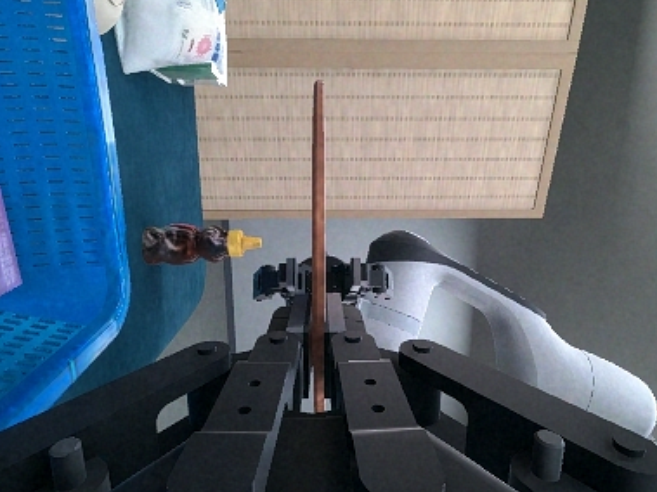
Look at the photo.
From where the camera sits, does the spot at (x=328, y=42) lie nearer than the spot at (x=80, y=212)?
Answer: No.
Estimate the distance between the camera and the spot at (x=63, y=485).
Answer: Around 7.5 centimetres.
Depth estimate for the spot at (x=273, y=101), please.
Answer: Around 120.7 centimetres.
